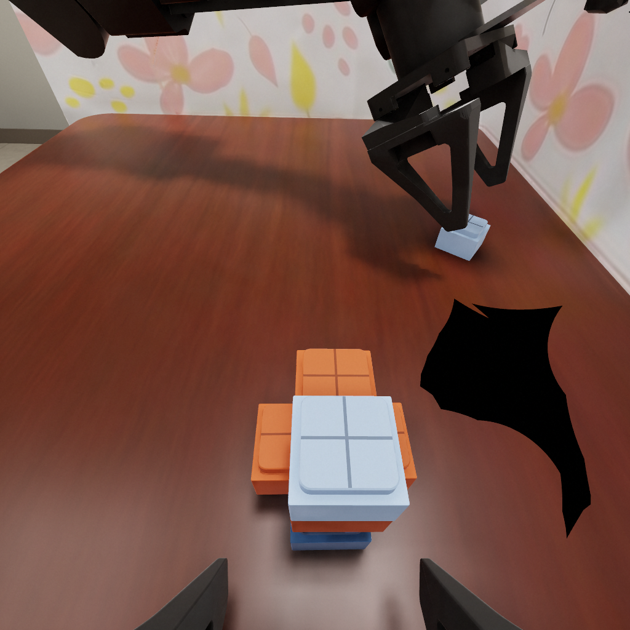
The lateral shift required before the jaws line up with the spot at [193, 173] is 14.2cm to the left.
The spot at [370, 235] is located 25.6cm from the end effector's fingertips.
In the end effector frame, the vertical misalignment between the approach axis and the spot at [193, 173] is 22.6cm up.
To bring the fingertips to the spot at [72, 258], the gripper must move 20.3cm to the left, 11.7cm up and 17.8cm forward.
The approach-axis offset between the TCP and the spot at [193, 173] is 29.3cm.
